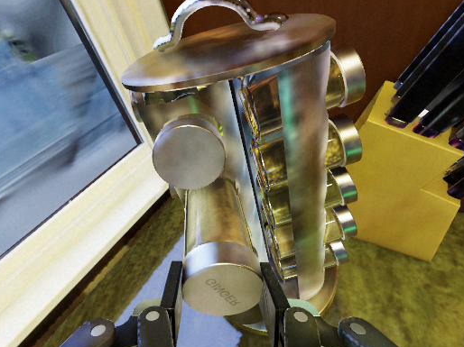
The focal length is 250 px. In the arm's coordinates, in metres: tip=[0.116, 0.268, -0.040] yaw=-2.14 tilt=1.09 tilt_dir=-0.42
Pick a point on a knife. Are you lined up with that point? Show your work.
Knife: at (452, 51)
Going straight down, the gripper lands at: (226, 285)
Gap right in the picture ≈ 0.200 m
Gap up in the picture ≈ 0.138 m
Picture right, in the arm's axes = (cos(yaw), sin(yaw)) = (cos(-2.14), sin(-2.14)) = (-0.539, -0.842)
Picture up, in the arm's axes = (-sin(yaw), cos(yaw)) = (0.842, -0.539)
Move = gap right * picture right + gap up * picture up = 0.200 * (-0.539, -0.842) + 0.138 * (0.842, -0.539) = (0.008, -0.243) m
Goal = tip + move = (0.116, 0.268) + (0.008, -0.243) = (0.124, 0.025) m
Distance to move = sqrt(0.008^2 + (-0.243)^2) = 0.243 m
Lined up (within 0.02 m)? 0.243 >= 0.02, so no
